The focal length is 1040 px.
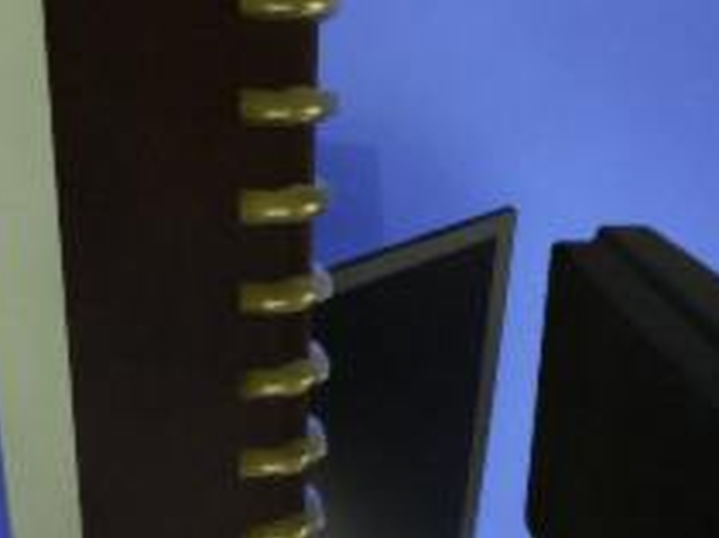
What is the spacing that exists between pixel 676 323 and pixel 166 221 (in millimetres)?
28

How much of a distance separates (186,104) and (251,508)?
0.026 meters

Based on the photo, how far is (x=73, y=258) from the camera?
0.187ft

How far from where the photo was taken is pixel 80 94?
0.174 ft

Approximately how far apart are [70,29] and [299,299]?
0.020 m

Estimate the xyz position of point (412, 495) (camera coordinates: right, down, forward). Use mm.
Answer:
(40, 181, 859)

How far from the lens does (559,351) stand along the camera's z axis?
0.071 meters

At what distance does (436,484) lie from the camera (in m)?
0.875

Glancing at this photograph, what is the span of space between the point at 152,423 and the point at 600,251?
31 mm

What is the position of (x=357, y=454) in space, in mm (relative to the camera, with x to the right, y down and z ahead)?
(-3, 137, 789)

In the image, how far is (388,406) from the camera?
2.584 ft

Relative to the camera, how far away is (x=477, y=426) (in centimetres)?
87.6

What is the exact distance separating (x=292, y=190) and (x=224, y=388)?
0.043 feet

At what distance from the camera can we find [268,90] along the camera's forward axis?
54 millimetres

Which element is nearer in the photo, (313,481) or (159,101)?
(159,101)

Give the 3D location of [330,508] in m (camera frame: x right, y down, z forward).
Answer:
(-0.024, 0.179, 0.797)

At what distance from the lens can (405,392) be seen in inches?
31.24

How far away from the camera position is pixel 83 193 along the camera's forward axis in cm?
5.5
